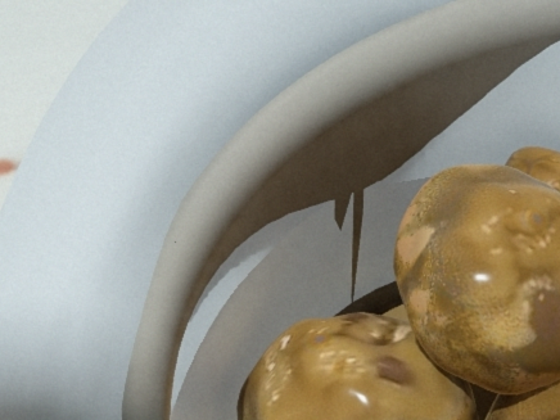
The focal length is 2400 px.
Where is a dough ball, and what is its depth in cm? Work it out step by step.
Pixel: (477, 261)
Edges: (468, 164), (535, 389)
Apparent size = √((535 − 468)² + (389 − 164)²) = 235 px
Actual size ≈ 4.7 cm
Distance from the camera = focal length × actual size / apparent size = 2400 × 4.7 / 235 = 48.0 cm
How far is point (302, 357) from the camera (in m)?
0.47
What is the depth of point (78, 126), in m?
0.46
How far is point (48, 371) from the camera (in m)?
0.41
